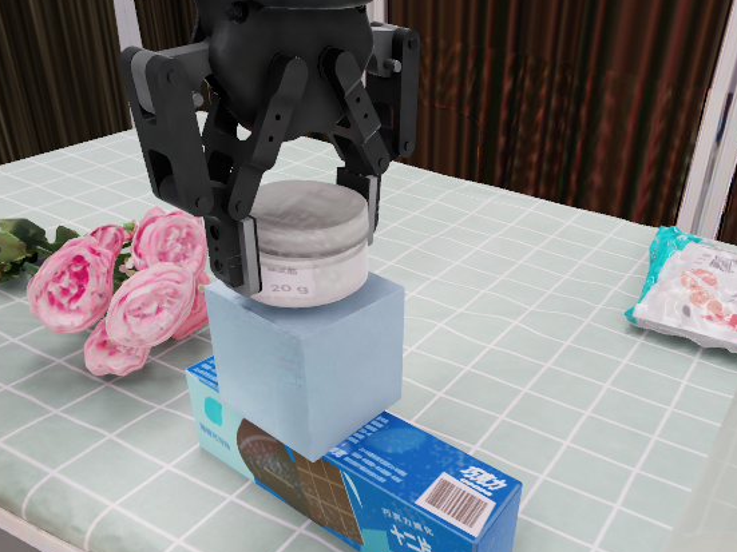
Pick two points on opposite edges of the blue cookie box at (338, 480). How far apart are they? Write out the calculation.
True size ~ 7.4 cm
Edges: (314, 520), (384, 410)
Size in the image = sqrt((384 - 314)**2 + (520 - 410)**2) = 130 px
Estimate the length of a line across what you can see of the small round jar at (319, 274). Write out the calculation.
True size ~ 5.0 cm
Edges: (262, 282), (367, 268)
Size in the image = sqrt((367 - 262)**2 + (282 - 268)**2) = 106 px
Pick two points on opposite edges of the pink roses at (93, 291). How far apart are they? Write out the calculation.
True size ~ 9.6 cm
Edges: (88, 232), (101, 375)
Size in the image = sqrt((101 - 88)**2 + (375 - 232)**2) = 144 px
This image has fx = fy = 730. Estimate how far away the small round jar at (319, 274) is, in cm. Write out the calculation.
Distance from the camera = focal length * true size / size in the image = 730 * 5.0 / 106 = 34.4 cm
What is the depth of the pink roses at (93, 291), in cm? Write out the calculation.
Distance from the camera = focal length * true size / size in the image = 730 * 9.6 / 144 = 48.7 cm
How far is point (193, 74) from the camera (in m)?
0.272
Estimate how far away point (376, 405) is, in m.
0.400
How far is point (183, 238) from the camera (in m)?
0.498
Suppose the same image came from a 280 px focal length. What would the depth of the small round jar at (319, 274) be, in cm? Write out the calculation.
Distance from the camera = focal length * true size / size in the image = 280 * 5.0 / 106 = 13.2 cm
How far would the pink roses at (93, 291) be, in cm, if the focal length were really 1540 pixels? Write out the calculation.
Distance from the camera = focal length * true size / size in the image = 1540 * 9.6 / 144 = 102.7 cm
